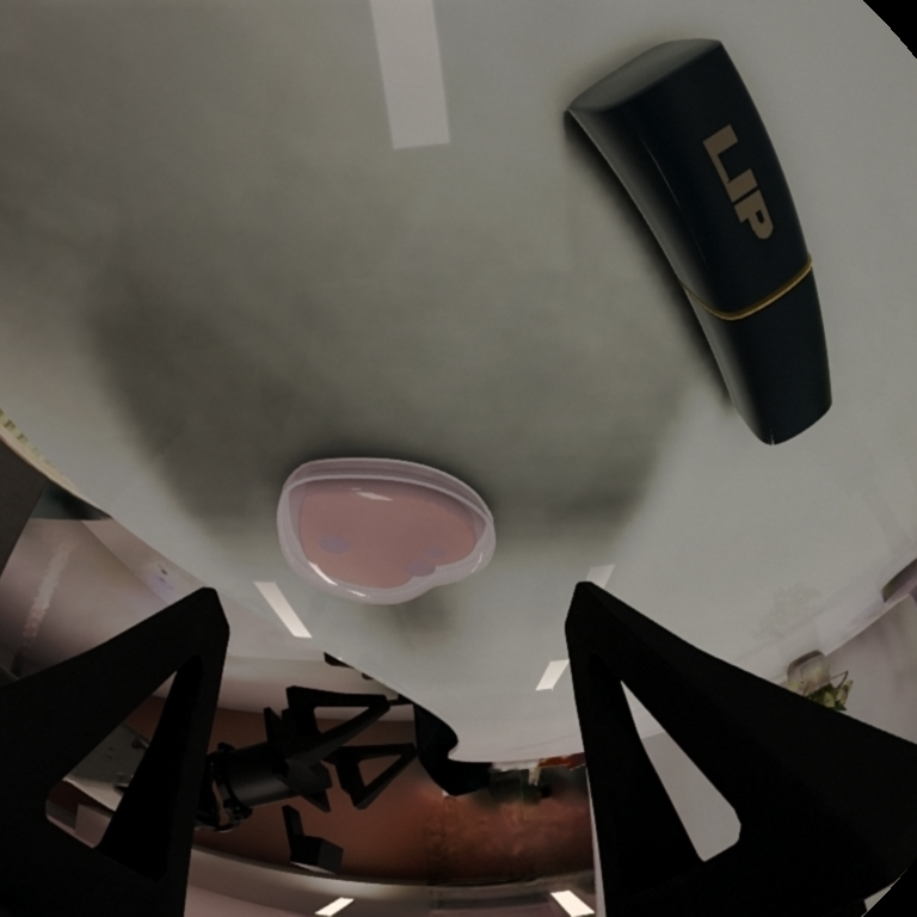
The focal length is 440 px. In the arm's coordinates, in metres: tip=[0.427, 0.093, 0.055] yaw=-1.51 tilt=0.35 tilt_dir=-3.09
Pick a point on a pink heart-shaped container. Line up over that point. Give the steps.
Pink heart-shaped container: at (336, 536)
Going straight down, the gripper lands at: (394, 545)
Error right in the image ≈ -0.014 m
Error up in the image ≈ 0.004 m
Image right, in the arm's axes = (cos(yaw), sin(yaw)) = (cos(-1.51), sin(-1.51)) = (0.061, -0.998)
Image up, in the arm's axes = (-sin(yaw), cos(yaw)) = (0.998, 0.061)
Move = error right × image right + error up × image up = -0.014 × (0.061, -0.998) + 0.004 × (0.998, 0.061) = (0.003, 0.014) m
New position = tip + move = (0.427, 0.093) + (0.003, 0.014) = (0.430, 0.107) m
Distance to move = √(0.003² + 0.014²) = 0.014 m
Already lined up (within 0.02 m)? 0.014 < 0.02, so yes
